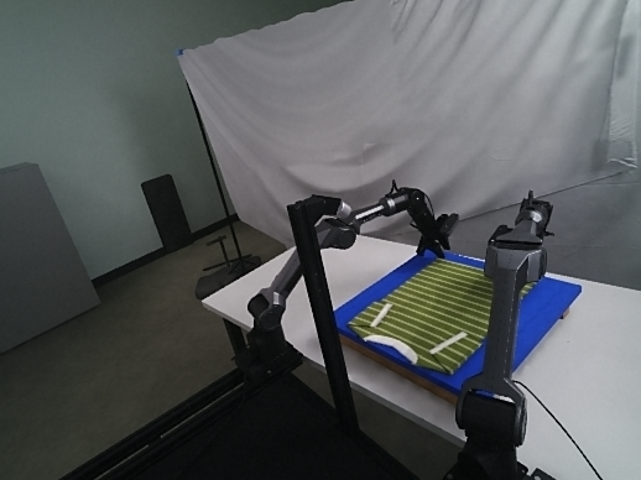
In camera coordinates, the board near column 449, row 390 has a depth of 0.88 meters.
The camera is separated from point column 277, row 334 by 1.10 meters.
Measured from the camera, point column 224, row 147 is 2.60 meters away.
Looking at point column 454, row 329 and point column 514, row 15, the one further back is point column 514, row 15.
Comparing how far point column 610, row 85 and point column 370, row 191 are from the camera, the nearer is point column 610, row 85.
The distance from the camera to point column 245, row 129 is 2.43 meters.
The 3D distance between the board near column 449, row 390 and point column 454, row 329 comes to 0.18 meters.
